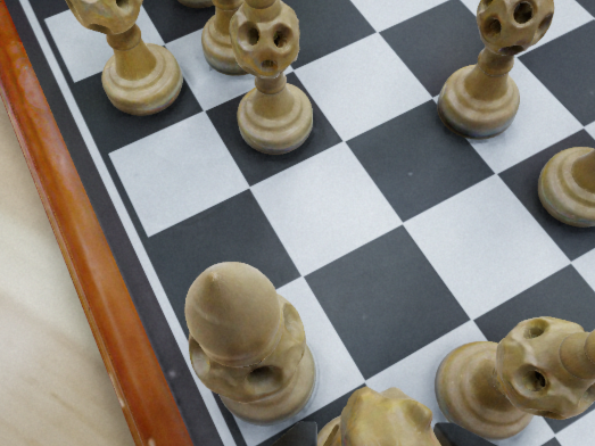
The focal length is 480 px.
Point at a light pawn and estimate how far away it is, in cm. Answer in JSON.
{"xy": [517, 17], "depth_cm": 14.4}
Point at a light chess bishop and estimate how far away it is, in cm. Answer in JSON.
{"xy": [248, 345], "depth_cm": 7.6}
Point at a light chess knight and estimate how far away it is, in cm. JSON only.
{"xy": [370, 443], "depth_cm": 5.6}
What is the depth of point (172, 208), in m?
0.170
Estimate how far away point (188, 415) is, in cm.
14.4
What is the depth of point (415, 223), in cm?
16.5
